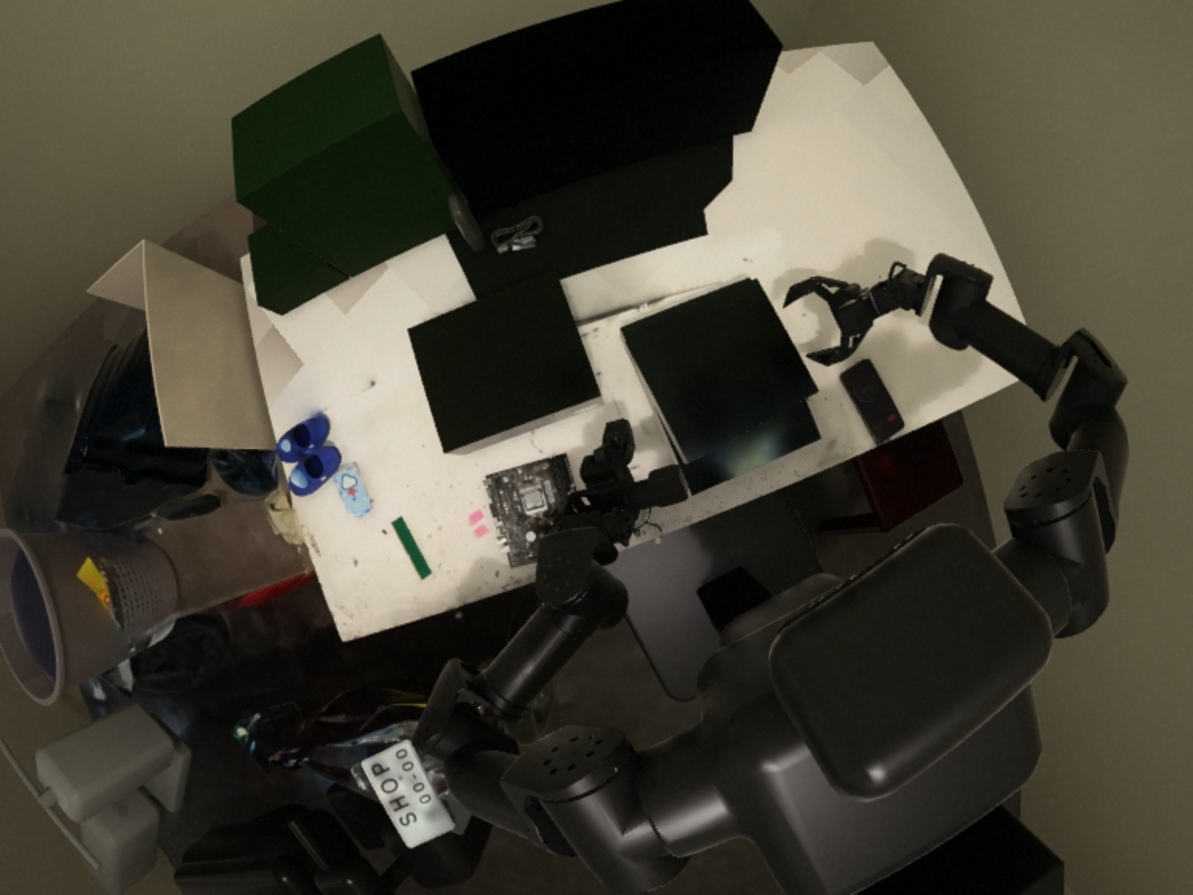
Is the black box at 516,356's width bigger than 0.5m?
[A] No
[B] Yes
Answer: A
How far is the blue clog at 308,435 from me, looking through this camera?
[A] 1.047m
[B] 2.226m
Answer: A
